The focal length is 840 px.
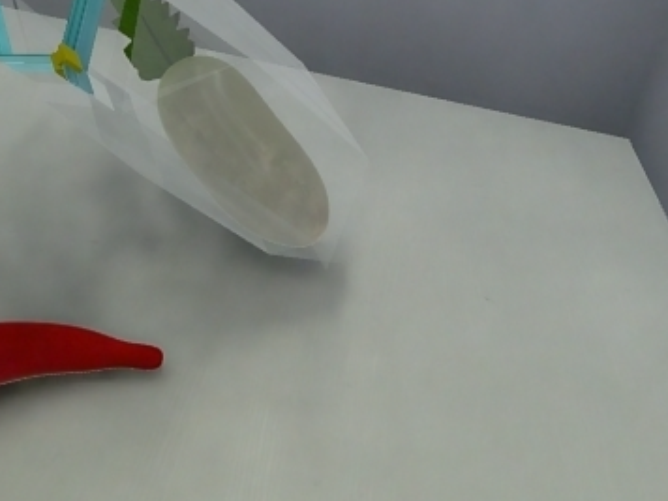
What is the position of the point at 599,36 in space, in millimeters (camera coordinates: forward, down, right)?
(808, -194, 243)

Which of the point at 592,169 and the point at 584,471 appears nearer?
the point at 584,471

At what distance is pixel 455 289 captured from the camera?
0.497 meters

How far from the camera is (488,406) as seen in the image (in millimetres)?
404

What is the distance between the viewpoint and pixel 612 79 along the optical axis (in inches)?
32.43

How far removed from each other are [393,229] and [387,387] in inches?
6.68

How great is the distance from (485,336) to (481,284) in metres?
0.058

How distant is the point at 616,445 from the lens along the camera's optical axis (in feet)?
1.300

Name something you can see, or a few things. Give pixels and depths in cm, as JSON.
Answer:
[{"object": "clear zip top bag", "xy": [273, 162], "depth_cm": 40.5}]

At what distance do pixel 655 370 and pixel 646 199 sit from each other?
0.254m

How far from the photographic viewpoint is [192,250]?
47.8 cm

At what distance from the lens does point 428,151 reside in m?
0.687

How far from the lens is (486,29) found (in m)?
0.816

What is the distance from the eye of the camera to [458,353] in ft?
1.439

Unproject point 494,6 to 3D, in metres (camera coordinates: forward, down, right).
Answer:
(0.806, -0.222, 0.146)

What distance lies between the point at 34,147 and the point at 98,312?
7.74 inches

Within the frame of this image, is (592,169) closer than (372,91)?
Yes

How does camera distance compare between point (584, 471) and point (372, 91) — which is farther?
point (372, 91)
